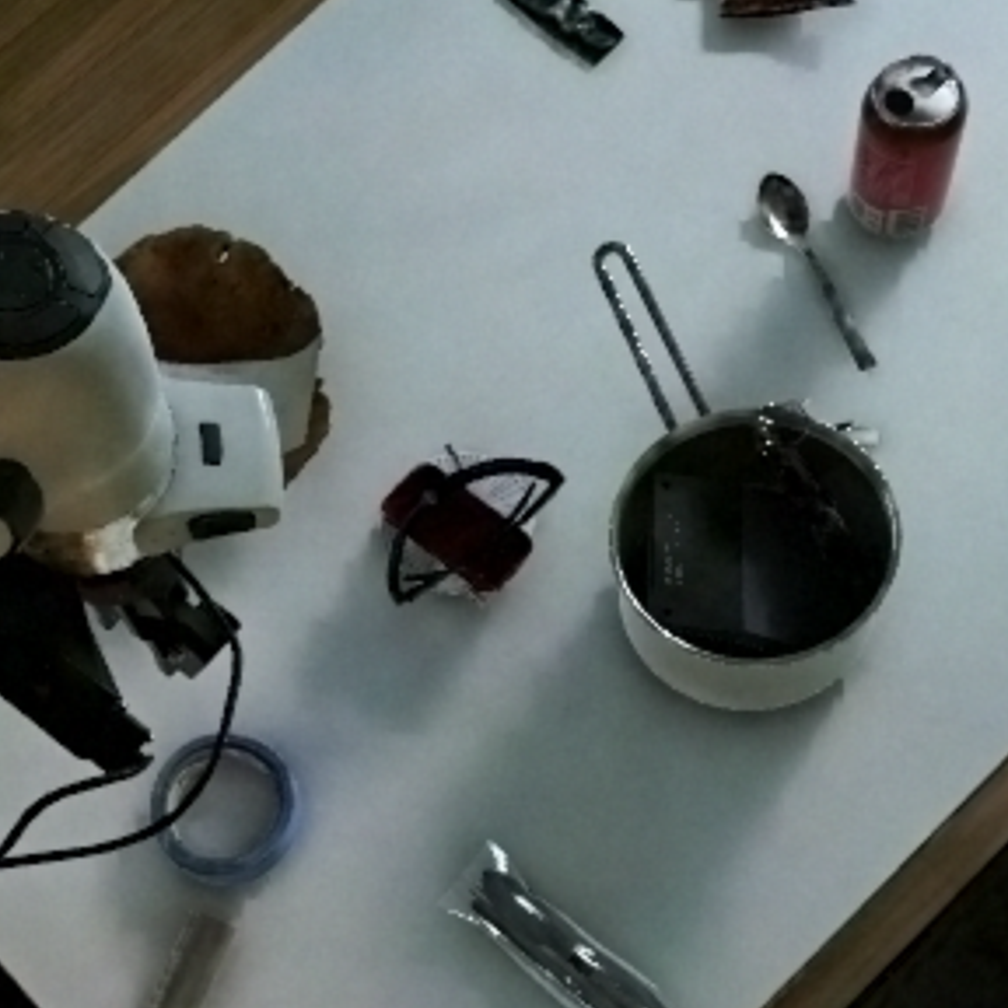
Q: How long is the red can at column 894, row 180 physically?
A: 0.122 m.
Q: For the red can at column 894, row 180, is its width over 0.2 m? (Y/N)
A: N.
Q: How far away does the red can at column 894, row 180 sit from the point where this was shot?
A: 1.195 m.
